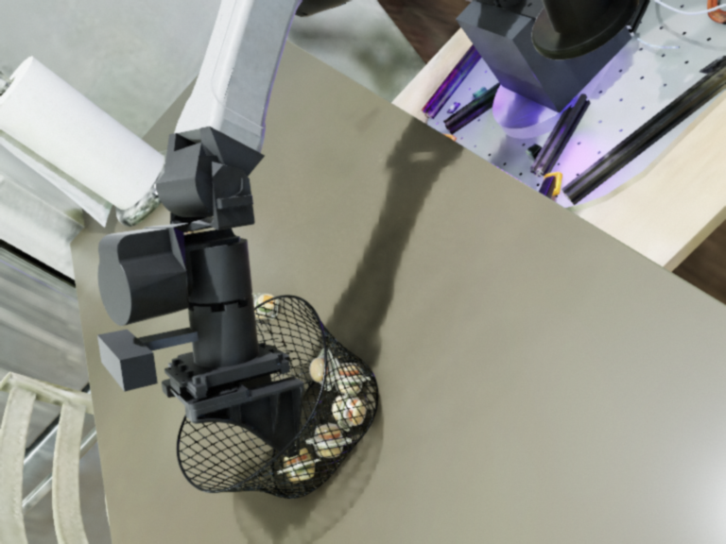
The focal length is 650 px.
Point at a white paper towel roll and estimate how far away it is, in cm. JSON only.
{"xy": [60, 116], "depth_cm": 111.8}
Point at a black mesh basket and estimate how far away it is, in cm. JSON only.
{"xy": [319, 322], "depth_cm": 58.9}
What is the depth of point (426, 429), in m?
0.59
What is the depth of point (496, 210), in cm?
68.0
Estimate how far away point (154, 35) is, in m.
1.95
